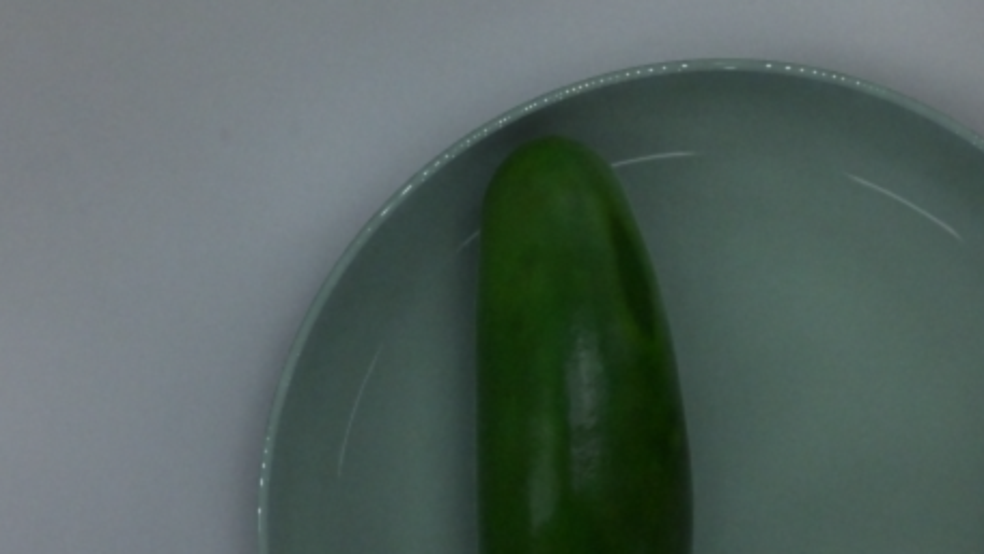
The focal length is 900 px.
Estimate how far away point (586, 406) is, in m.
0.174
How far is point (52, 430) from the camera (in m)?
0.224
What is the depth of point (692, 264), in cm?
21.6
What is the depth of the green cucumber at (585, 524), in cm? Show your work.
Actual size ≈ 4.5 cm
Edge pixels: (475, 524), (693, 524)
Apparent size = 693 - 475 = 218 px
Depth = focal length · actual size / apparent size = 900 · 4.5 / 218 = 18.6 cm
